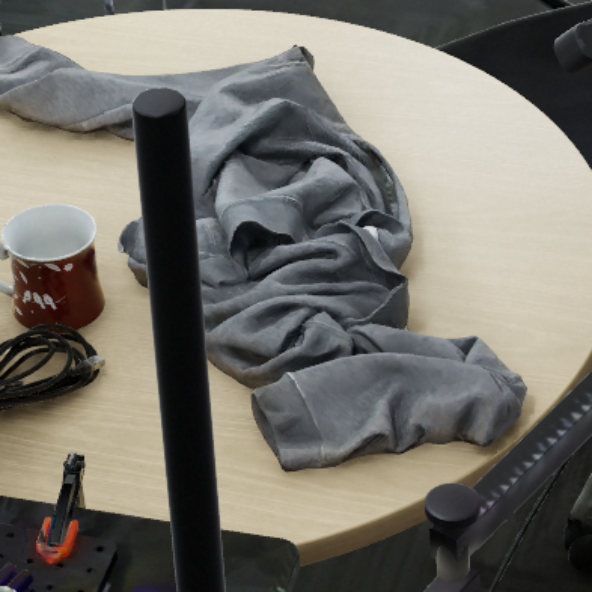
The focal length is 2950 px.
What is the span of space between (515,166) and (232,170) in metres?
0.307

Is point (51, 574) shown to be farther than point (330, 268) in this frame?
No

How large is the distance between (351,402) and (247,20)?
711 mm

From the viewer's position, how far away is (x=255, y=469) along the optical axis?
2.717m

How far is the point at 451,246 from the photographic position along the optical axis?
9.738 ft

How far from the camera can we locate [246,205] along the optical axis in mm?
2865

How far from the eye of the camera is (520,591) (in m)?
3.662

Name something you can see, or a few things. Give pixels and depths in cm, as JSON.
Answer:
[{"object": "grey sweatshirt", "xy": [344, 297], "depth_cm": 280.6}]

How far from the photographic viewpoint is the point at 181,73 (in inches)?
127.62

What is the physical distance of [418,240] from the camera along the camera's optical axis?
2.979m

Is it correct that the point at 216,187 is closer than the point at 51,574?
No

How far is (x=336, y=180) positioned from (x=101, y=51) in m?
0.455

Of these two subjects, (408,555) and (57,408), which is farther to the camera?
(408,555)

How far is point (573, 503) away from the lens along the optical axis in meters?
3.785

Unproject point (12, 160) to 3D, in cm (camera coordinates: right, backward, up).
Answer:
(-30.1, -312.7, 14.4)

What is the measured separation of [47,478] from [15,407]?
110mm

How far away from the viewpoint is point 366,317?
2.810 metres

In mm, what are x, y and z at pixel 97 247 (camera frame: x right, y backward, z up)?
(-202, -2997, 49)
